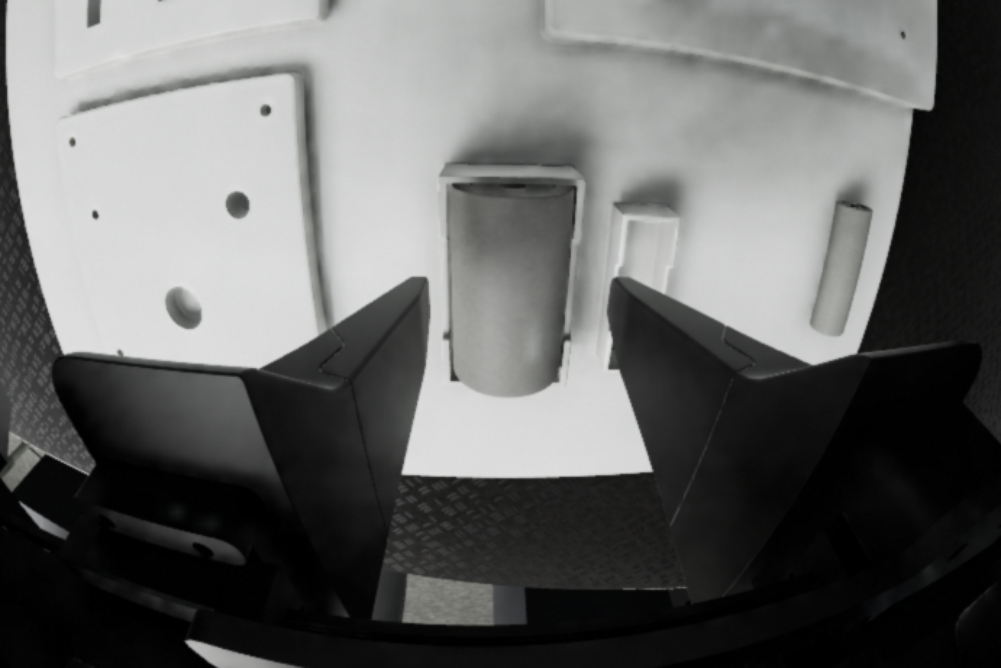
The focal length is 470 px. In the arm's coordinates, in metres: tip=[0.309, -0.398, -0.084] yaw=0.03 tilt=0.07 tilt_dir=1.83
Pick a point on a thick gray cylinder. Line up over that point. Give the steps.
Thick gray cylinder: at (494, 306)
Going straight down, the gripper lands at: (518, 285)
Error right in the image ≈ -0.005 m
Error up in the image ≈ -0.006 m
Image right, in the arm's axes = (cos(yaw), sin(yaw)) = (cos(0.03), sin(0.03)) = (1.000, 0.030)
Image up, in the arm's axes = (-sin(yaw), cos(yaw)) = (-0.030, 1.000)
Move = error right × image right + error up × image up = -0.005 × (1.000, 0.030) + (-0.006) × (-0.030, 1.000) = (-0.005, -0.006) m
New position = tip + move = (0.309, -0.398) + (-0.005, -0.006) = (0.304, -0.404) m
Length of the move = √((-0.005)² + (-0.006)²) = 0.008 m
Already lined up (within 0.02 m)? 0.008 < 0.02, so yes
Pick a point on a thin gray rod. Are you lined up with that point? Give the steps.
Thin gray rod: at (845, 280)
Going straight down, the gripper lands at: (518, 285)
Error right in the image ≈ 0.123 m
Error up in the image ≈ -0.006 m
Image right, in the arm's axes = (cos(yaw), sin(yaw)) = (cos(0.03), sin(0.03)) = (1.000, 0.030)
Image up, in the arm's axes = (-sin(yaw), cos(yaw)) = (-0.030, 1.000)
Move = error right × image right + error up × image up = 0.123 × (1.000, 0.030) + (-0.006) × (-0.030, 1.000) = (0.123, -0.002) m
New position = tip + move = (0.309, -0.398) + (0.123, -0.002) = (0.432, -0.400) m
Length of the move = √(0.123² + (-0.002)²) = 0.123 m
Lined up (within 0.02 m)? 0.123 ≥ 0.02, so no
